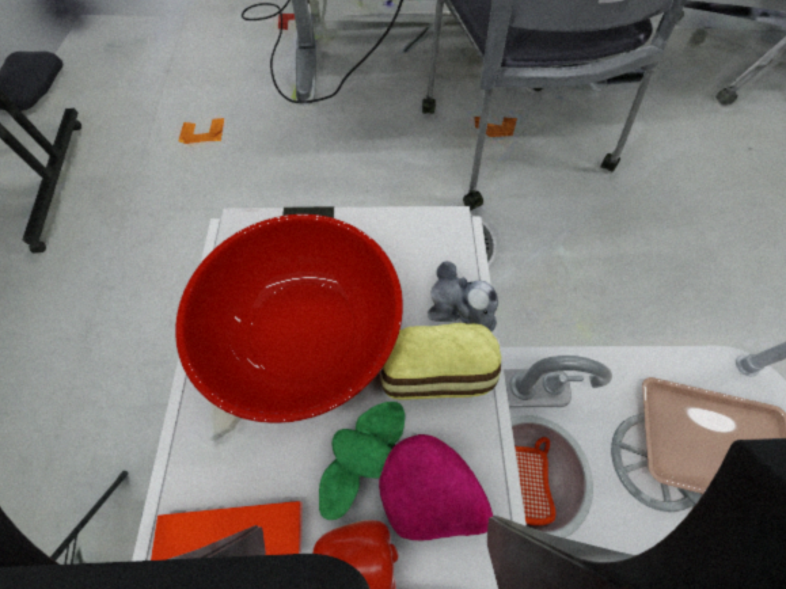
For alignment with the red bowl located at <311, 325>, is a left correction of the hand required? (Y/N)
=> Y
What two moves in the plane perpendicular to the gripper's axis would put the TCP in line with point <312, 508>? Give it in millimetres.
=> left: 43 and down: 130
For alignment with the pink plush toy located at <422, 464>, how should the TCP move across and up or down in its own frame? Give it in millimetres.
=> right: 29 and down: 89
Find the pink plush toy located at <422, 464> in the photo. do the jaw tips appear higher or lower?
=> lower
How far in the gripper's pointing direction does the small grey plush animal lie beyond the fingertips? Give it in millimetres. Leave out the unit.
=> 200
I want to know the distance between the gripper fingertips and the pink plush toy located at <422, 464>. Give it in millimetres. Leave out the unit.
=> 152
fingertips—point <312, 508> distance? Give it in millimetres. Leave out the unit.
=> 187
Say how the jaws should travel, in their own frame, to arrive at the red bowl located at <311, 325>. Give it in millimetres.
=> left: 52, down: 43 and forward: 223
